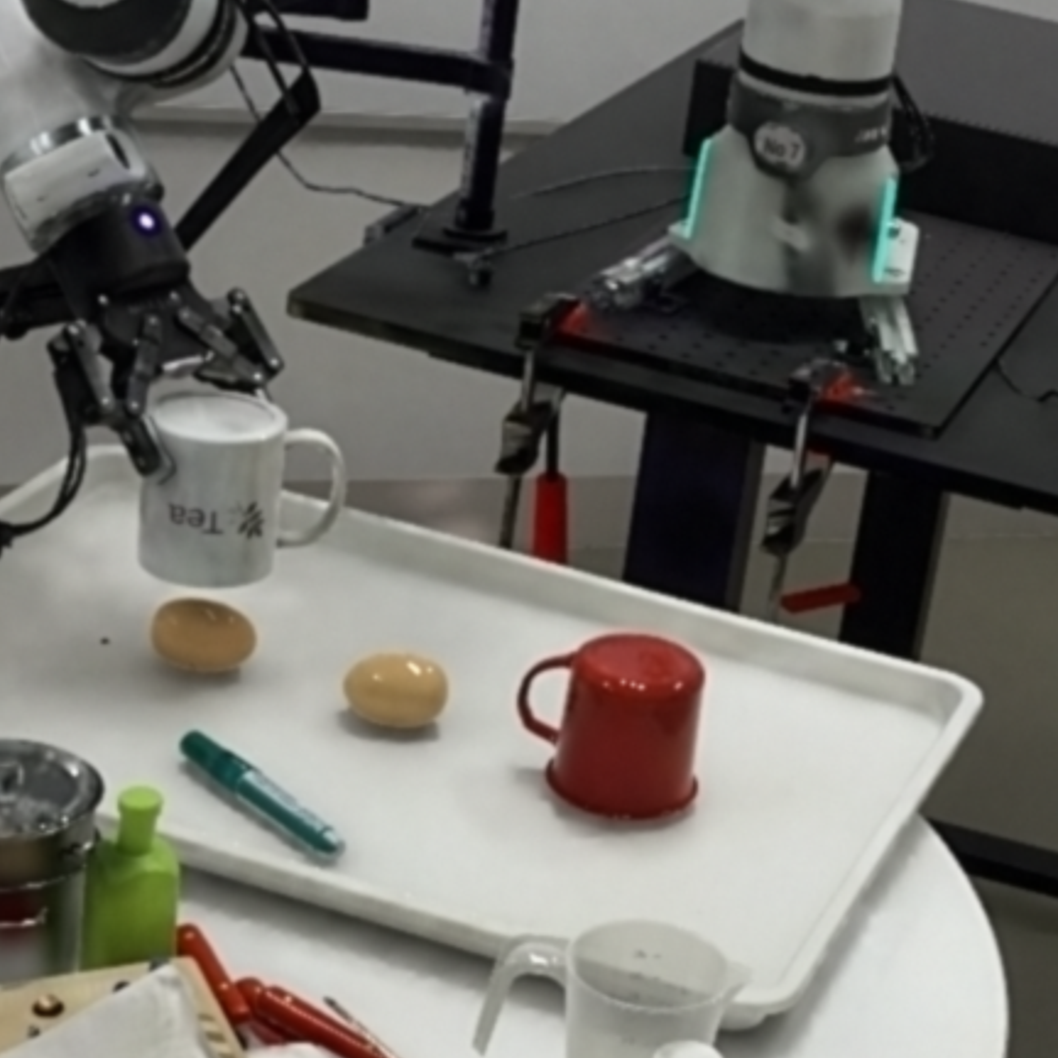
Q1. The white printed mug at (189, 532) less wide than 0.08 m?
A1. No

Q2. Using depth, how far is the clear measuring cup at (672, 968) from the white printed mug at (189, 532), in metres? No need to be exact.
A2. 0.5

